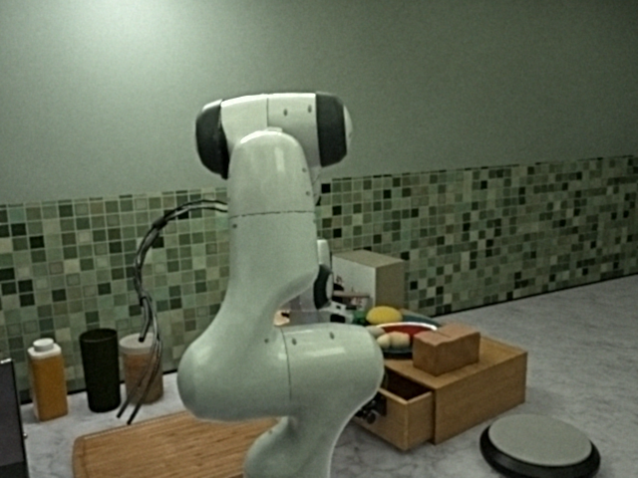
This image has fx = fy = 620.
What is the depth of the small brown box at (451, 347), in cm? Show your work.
Real size ≈ 15.5 cm
Edges: (412, 359), (480, 340)
Size in pixels = sqrt((480 - 412)^2 + (359 - 340)^2) = 71 px
Depth = focal length * real size / size in pixels = 620 * 15.5 / 71 = 135.4 cm
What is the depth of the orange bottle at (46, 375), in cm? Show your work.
Real size ≈ 16.3 cm
Edges: (44, 351), (52, 420)
Size in pixels = sqrt((52 - 44)^2 + (420 - 351)^2) = 69 px
Depth = focal length * real size / size in pixels = 620 * 16.3 / 69 = 146.5 cm
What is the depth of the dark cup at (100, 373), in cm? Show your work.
Real size ≈ 19.5 cm
Edges: (97, 328), (104, 413)
Size in pixels = sqrt((104 - 97)^2 + (413 - 328)^2) = 85 px
Depth = focal length * real size / size in pixels = 620 * 19.5 / 85 = 142.2 cm
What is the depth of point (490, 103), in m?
1.990
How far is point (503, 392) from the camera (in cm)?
138.8
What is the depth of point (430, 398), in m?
1.254
